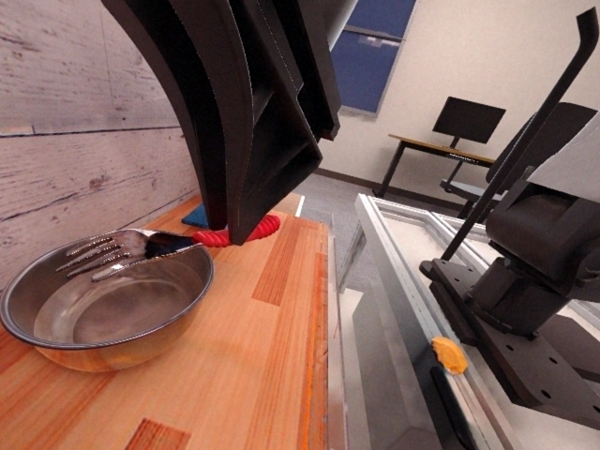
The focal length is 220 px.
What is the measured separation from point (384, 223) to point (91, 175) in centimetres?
50.1

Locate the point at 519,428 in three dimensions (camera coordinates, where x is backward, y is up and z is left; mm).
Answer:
(-227, -197, -210)

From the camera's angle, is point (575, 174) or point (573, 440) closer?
point (575, 174)

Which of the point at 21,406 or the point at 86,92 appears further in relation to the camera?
the point at 86,92

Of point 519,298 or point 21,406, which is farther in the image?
point 519,298

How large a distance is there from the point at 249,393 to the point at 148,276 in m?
0.145

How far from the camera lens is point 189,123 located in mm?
109

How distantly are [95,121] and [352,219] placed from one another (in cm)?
191.9

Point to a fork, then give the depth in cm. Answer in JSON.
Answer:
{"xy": [128, 239], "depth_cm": 9.5}

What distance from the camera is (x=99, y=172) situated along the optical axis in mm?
202

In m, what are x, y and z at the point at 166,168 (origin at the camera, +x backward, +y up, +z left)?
(-0.295, 0.078, 0.188)

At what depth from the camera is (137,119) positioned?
228mm

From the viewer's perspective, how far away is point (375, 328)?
0.555 m

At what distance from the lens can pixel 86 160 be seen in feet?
0.614

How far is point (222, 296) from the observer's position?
215mm

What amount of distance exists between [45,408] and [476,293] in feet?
1.228

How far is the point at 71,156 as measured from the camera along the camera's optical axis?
17.4 cm

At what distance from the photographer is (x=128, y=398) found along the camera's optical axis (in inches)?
5.12
